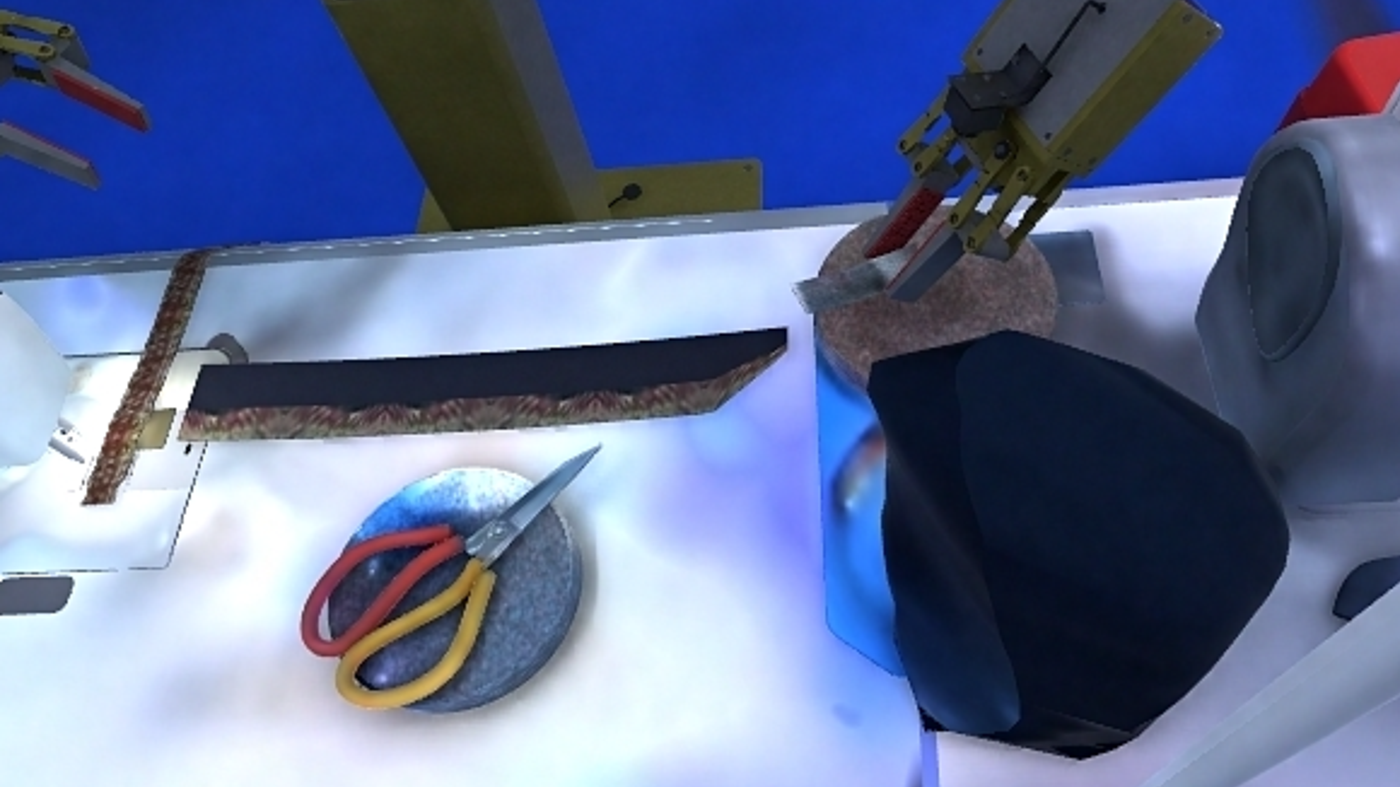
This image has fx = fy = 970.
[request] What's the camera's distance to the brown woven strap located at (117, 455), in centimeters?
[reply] 68.0 cm
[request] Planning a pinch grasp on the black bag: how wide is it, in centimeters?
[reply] 19.8 cm
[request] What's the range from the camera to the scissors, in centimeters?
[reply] 56.2 cm
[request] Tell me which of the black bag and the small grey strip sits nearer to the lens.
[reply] the black bag
